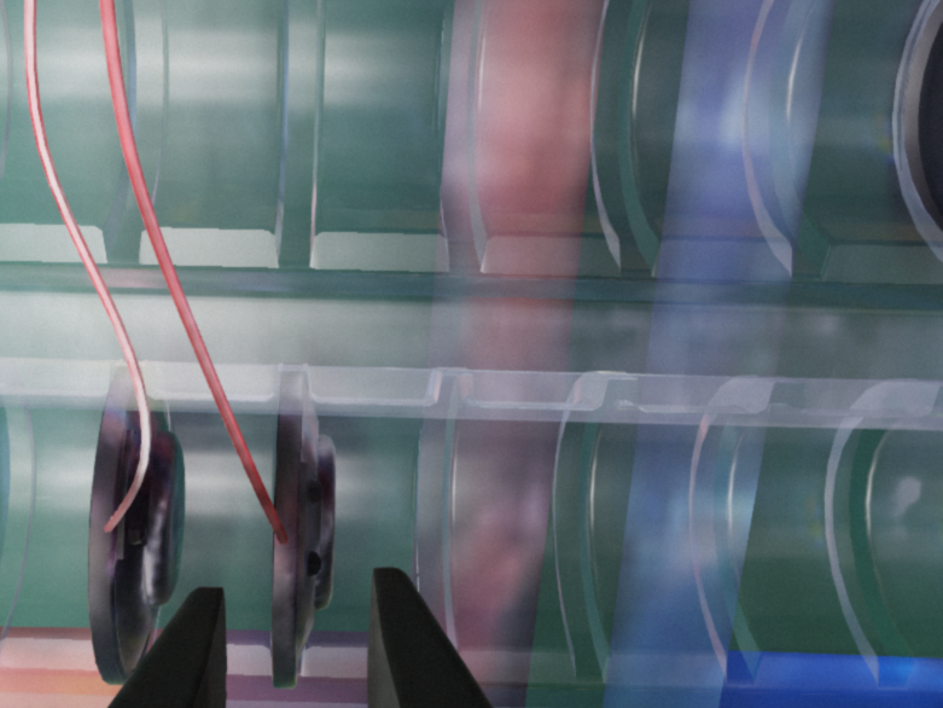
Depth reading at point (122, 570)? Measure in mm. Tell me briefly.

Point (122, 570) sits 121 mm from the camera.

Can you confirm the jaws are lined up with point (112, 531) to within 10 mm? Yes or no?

no

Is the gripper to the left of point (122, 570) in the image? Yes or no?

no

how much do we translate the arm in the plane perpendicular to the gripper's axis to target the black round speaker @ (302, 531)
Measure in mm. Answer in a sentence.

Aiming the tool tip at the black round speaker @ (302, 531) without moving forward requires 0 mm right and 4 mm up.

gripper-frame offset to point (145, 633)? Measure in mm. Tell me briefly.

Move 19 mm left, 16 mm down and 14 mm forward.

